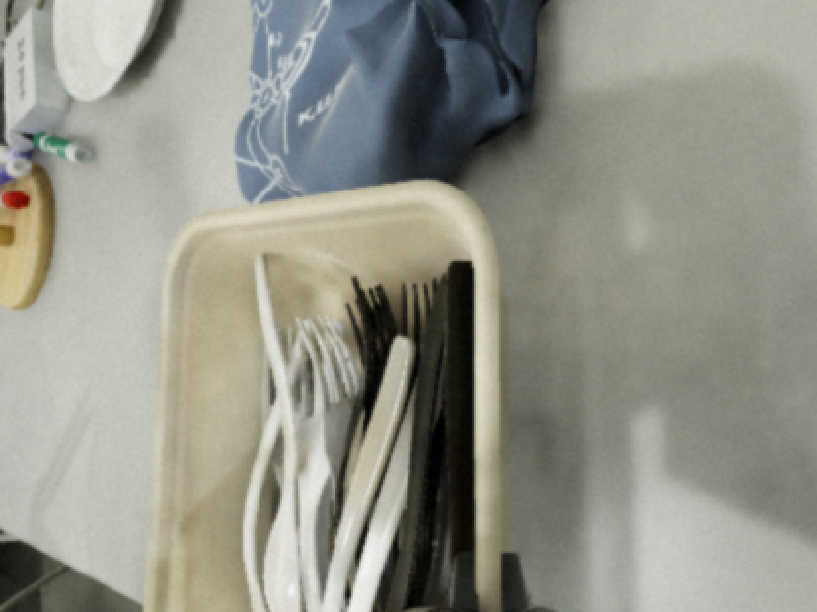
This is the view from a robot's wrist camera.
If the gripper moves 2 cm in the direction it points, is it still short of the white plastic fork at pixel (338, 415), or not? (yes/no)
Yes.
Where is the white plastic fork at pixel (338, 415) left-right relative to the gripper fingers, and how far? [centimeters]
5.2 cm to the left.
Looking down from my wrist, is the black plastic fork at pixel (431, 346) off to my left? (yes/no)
Yes.
